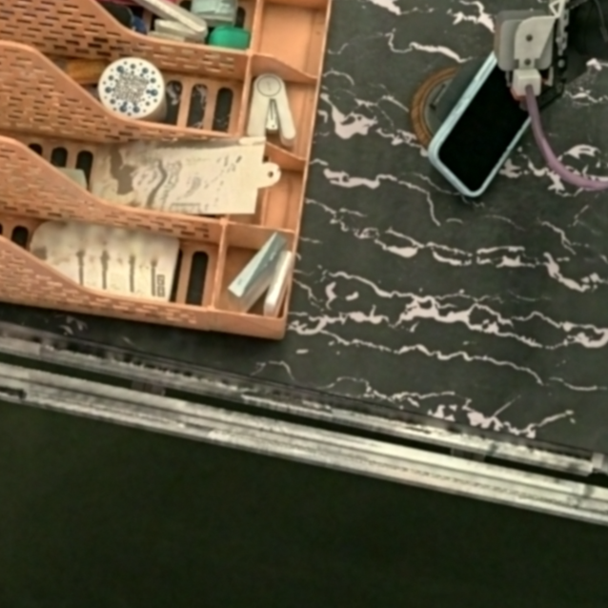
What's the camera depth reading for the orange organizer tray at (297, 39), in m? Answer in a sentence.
That's 2.06 m.
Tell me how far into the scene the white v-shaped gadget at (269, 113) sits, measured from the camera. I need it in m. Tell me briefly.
Depth: 2.00 m.
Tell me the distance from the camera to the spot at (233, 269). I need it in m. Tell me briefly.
Depth: 2.02 m.
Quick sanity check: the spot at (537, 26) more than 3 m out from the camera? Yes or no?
No
